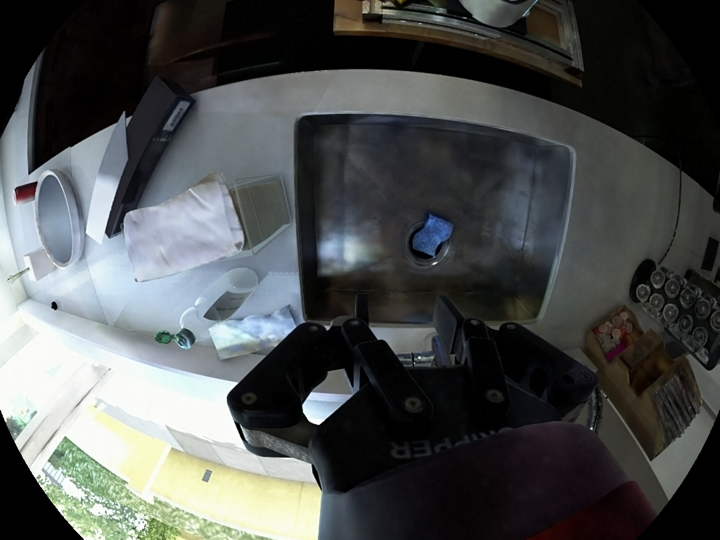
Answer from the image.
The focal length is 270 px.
### Can you tell how far point (325, 65) is from the camera?
Approximately 102.3 cm.

### In this picture, how far from the camera is point (263, 325)?
Approximately 54.7 cm.

### depth from camera for the clear bottle located at (203, 313)
Approximately 34.3 cm.

### What's the depth to the white towel located at (156, 232)?
Approximately 29.6 cm.

### In this picture, how far from the camera is the wooden condiment organizer located at (635, 389)?
Approximately 40.1 cm.

### I want to know how far the long black box located at (163, 126) is from the camera.
Approximately 34.8 cm.

### The round plate located at (61, 228) — depth?
Approximately 43.2 cm.

